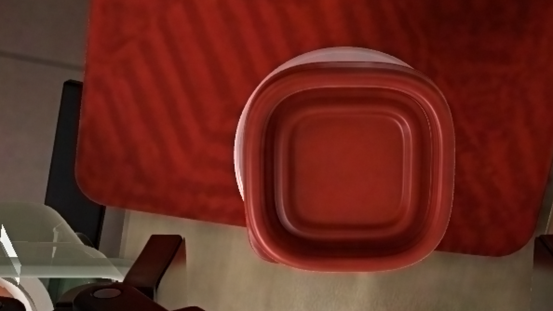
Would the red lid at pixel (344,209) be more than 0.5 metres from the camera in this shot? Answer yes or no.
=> no
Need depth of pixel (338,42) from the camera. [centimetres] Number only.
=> 33.4
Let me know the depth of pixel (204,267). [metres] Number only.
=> 0.359
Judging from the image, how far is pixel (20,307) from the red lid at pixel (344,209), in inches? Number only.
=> 5.9
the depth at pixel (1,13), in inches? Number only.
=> 48.8
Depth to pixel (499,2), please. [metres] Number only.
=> 0.329
